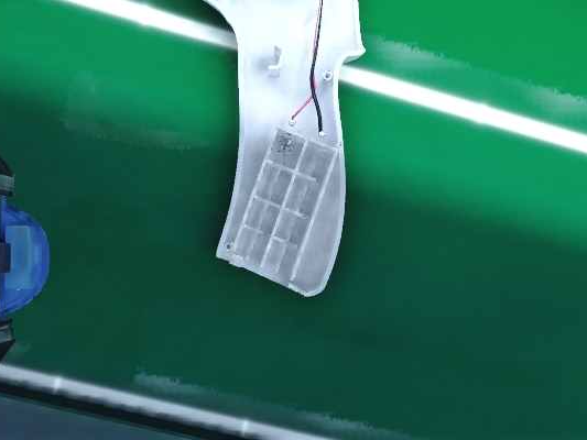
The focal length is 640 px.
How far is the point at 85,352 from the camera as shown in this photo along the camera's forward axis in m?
0.232

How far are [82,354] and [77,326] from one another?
0.034 feet

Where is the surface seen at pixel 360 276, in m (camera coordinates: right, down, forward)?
(0.025, 0.022, 0.242)

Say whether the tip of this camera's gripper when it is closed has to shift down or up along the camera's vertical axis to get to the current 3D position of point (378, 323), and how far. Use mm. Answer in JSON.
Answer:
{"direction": "down", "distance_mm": 30}

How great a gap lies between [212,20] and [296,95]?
0.044 metres

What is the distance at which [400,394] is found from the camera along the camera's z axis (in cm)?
24.1

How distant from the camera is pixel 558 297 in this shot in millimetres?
249

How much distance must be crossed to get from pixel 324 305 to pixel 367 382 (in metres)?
0.033

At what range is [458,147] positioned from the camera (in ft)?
0.817

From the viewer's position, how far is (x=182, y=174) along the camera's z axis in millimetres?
239

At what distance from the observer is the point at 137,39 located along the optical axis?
0.240 meters

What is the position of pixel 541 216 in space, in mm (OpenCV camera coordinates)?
(98, -2, 251)

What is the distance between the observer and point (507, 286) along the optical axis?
9.75 inches

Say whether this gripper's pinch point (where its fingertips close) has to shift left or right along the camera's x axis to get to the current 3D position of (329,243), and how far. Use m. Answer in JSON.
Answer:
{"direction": "right", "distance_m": 0.094}

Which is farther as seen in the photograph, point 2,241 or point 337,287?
point 337,287

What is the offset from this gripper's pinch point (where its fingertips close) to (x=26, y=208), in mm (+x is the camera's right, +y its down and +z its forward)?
(-15, -14, 79)

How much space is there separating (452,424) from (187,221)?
0.126 meters

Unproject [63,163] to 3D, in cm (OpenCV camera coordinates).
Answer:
(-8.4, -2.1, 23.5)

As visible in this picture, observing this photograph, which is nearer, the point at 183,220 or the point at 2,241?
the point at 2,241

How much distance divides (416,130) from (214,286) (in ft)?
0.322

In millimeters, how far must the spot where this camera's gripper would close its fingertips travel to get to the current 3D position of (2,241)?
13

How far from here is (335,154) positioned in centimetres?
22.6

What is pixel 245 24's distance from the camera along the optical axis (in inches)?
9.31
